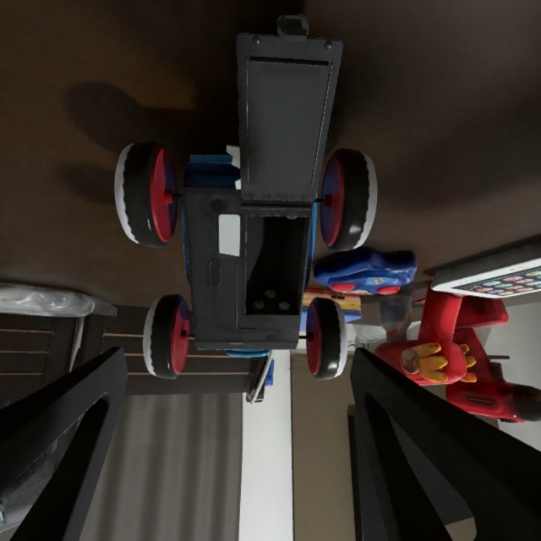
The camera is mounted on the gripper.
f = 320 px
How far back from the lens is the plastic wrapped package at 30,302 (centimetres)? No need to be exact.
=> 44cm
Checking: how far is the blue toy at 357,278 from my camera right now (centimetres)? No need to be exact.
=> 33cm
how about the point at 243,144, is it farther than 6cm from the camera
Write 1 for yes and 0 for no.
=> 1
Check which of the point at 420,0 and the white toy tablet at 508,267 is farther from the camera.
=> the white toy tablet at 508,267
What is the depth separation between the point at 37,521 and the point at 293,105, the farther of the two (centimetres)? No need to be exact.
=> 3cm
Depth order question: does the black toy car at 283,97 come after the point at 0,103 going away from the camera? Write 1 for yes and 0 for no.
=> 0
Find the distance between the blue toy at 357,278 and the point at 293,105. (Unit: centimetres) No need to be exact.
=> 24cm
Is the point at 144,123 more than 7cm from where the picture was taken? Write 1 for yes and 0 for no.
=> 1
